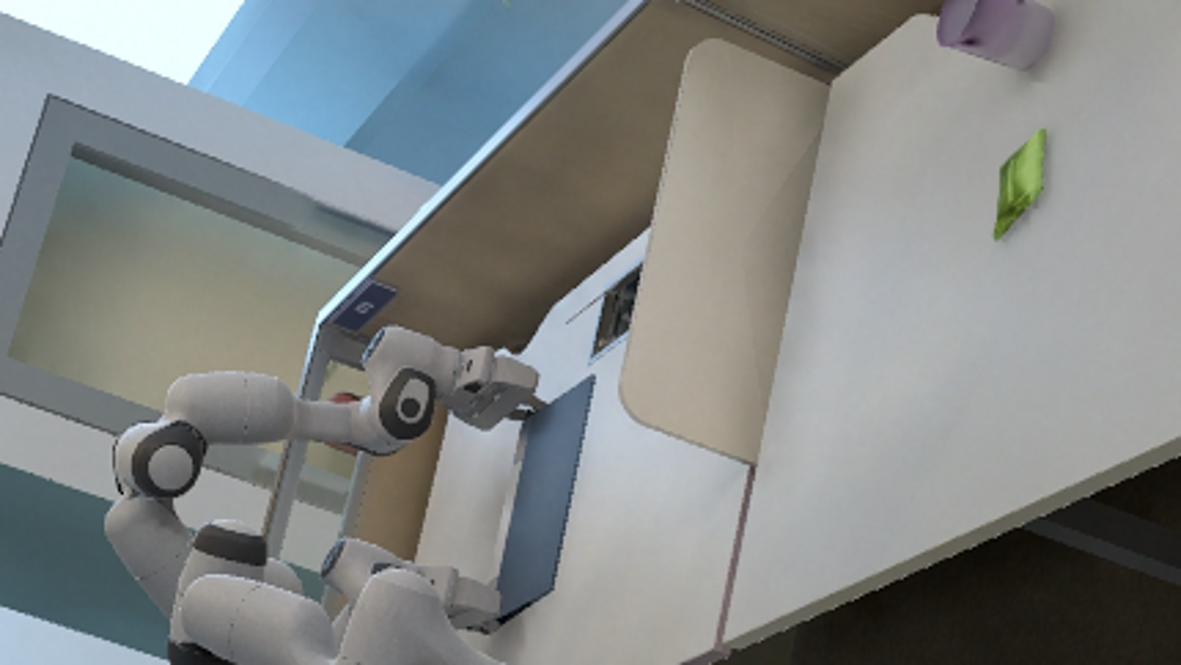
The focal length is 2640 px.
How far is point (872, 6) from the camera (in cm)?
334.7
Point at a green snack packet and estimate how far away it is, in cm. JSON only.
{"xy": [1025, 185], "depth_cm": 280.6}
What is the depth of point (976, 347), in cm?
282.6
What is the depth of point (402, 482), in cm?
466.8
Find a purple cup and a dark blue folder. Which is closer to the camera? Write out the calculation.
Purple cup: pixel (968, 31), depth ≈ 287.1 cm
Dark blue folder: pixel (512, 570), depth ≈ 403.8 cm
Comparison: 287.1 < 403.8
Closer to the camera: purple cup
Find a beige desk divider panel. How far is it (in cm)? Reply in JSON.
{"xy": [715, 331], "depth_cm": 333.2}
